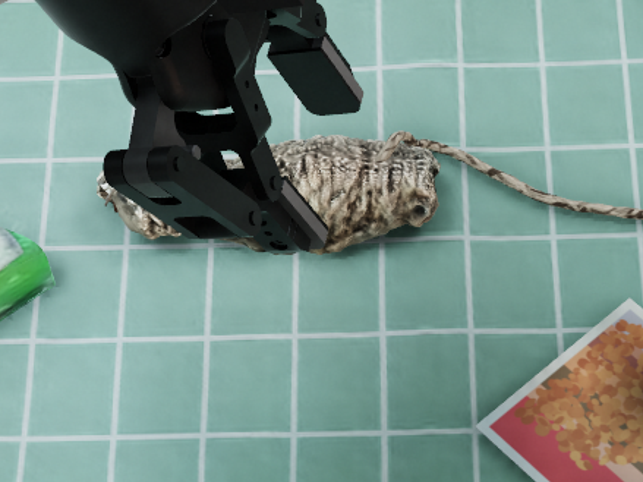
For the log: distance between pixel 142,378 and pixel 44,189? Report lengths in centimeters.
11.0
What's the z-distance of pixel 463,399 from the camera? Report lengths in centimeters.
91.8
What's the depth to pixel 90,131? Report lengths in centimeters.
99.3
How far away does pixel 596,328 sit from the point where this was shot? Report lengths in centimeters.
92.7
What depth does the camera see pixel 412,175 at? Report lengths in centimeters.
93.3
How far is pixel 44,189 from me, looking through this camera? Report lengths in centimeters.
97.8
